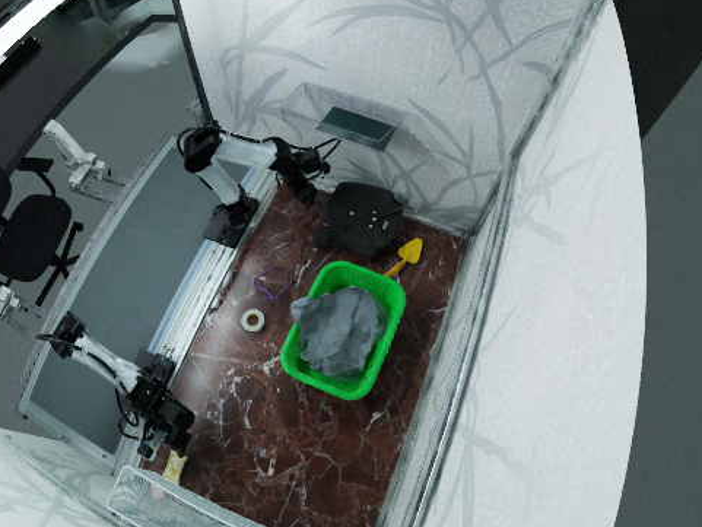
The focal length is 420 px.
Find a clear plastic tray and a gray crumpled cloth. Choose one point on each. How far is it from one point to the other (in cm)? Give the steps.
Clear plastic tray: at (317, 101), depth ~ 113.3 cm
Gray crumpled cloth: at (330, 351), depth ~ 118.1 cm
Difference in the image plane ~ 74.9 cm
Depth difference = 118.1 - 113.3 = 4.8 cm
Distance = sqrt(difference in the image plane**2 + depth difference**2) = sqrt(74.9**2 + 4.8**2) = 75.1 cm
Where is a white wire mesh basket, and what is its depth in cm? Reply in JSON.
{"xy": [139, 488], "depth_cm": 82.3}
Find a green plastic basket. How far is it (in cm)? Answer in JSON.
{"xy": [339, 275], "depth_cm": 126.0}
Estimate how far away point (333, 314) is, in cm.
121.4
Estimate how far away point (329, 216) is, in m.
1.334
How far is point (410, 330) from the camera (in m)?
1.274
